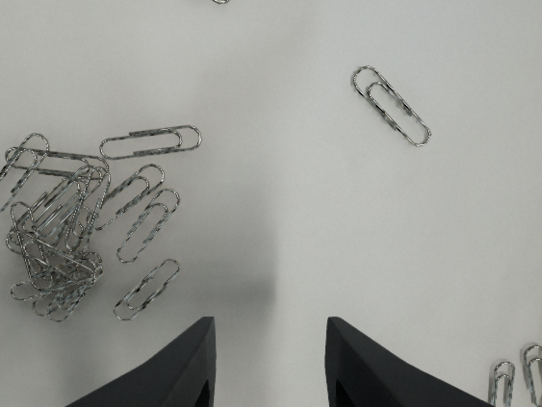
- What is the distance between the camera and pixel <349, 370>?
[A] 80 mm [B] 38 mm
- [A] 80 mm
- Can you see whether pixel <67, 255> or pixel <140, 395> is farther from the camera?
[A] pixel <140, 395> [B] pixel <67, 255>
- [B] pixel <67, 255>
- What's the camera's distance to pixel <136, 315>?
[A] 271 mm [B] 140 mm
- [B] 140 mm
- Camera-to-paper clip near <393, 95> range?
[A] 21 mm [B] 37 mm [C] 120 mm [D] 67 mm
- [C] 120 mm
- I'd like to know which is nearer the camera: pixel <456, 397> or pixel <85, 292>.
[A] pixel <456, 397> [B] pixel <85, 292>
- [A] pixel <456, 397>
